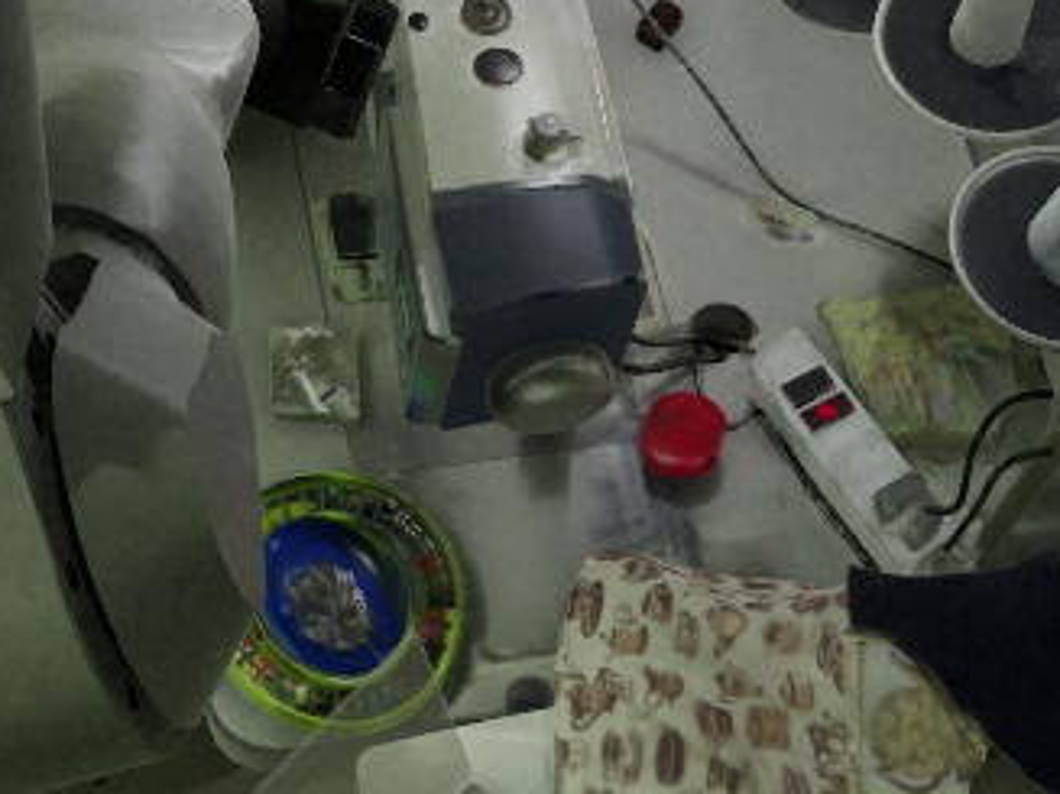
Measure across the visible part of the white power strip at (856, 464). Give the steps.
Real span ≈ 4.8 cm
Edge pixels: (823, 492), (887, 440)
Apparent span = √((887 − 823)² + (492 − 440)²) = 82 px
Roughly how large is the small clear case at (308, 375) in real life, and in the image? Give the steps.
Real span ≈ 5.2 cm
Edge pixels: (273, 375), (359, 375)
Apparent span = 359 − 273 = 86 px
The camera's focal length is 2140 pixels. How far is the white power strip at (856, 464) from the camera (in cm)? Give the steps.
Depth = focal length × real span ÷ apparent span = 2140 × 4.8 ÷ 82 = 125.3 cm
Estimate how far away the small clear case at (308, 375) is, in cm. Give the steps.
Depth = focal length × real span ÷ apparent span = 2140 × 5.2 ÷ 86 = 129.4 cm
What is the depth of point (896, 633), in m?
1.153
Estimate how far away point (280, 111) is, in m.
1.014
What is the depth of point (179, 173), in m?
0.655
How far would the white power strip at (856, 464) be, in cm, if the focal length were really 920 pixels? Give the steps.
Depth = focal length × real span ÷ apparent span = 920 × 4.8 ÷ 82 = 53.9 cm
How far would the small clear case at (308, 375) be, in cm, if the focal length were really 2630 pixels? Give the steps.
Depth = focal length × real span ÷ apparent span = 2630 × 5.2 ÷ 86 = 159.0 cm
